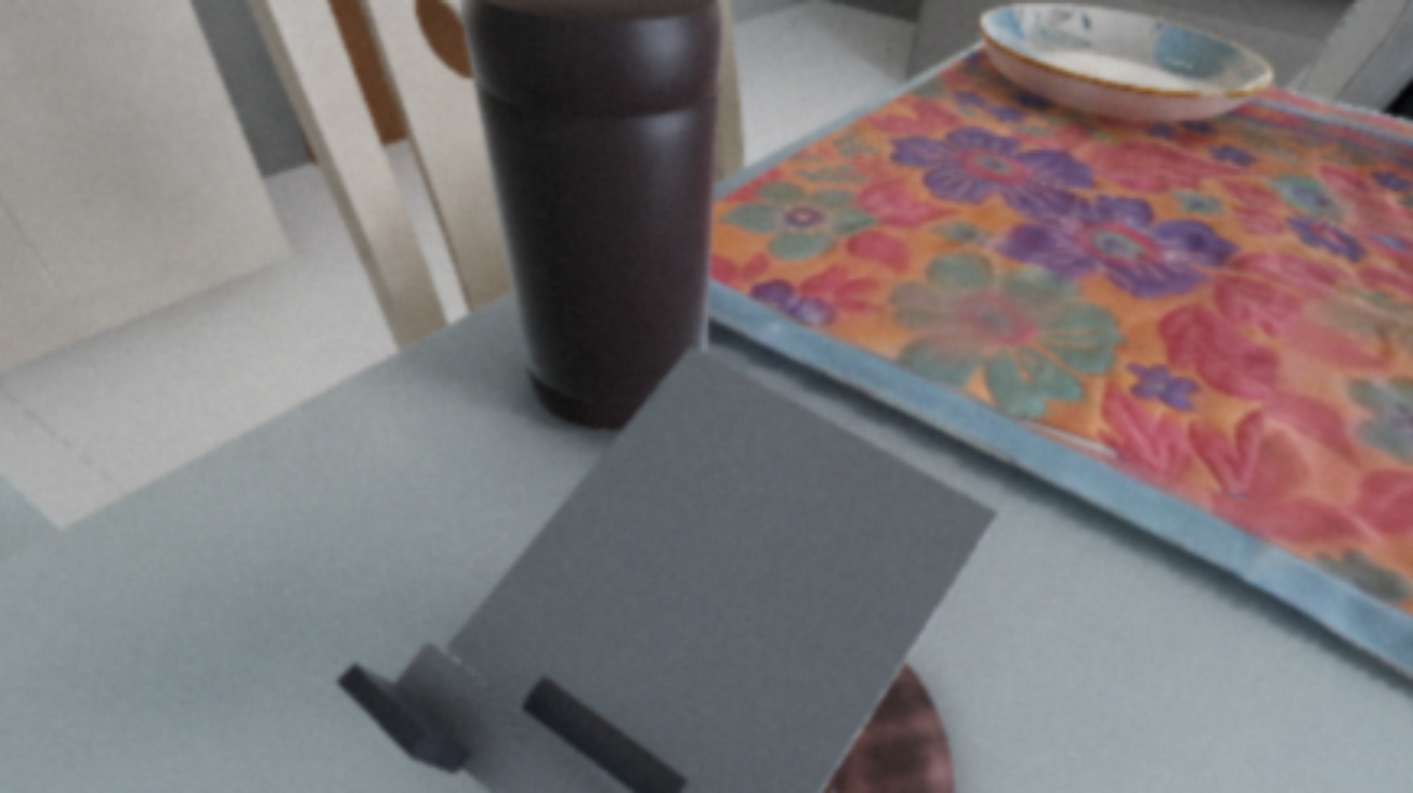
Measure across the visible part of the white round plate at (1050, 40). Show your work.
Physical size ≈ 18.2 cm
Edge pixels: (981, 36), (1259, 92)
Size in pixels = √((1259 - 981)² + (92 - 36)²) = 284 px
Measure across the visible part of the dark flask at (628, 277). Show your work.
Physical size ≈ 6.1 cm
Edge pixels: (510, 275), (711, 280)
Size in pixels = √((711 - 510)² + (280 - 275)²) = 201 px
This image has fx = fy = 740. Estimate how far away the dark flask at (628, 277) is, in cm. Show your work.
Depth = focal length × physical size / size in pixels = 740 × 6.1 / 201 = 22.5 cm
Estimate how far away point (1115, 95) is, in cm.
46.9
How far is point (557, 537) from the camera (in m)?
0.141
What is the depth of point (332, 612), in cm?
20.0
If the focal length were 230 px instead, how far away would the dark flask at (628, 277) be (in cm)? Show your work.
Depth = focal length × physical size / size in pixels = 230 × 6.1 / 201 = 7.0 cm
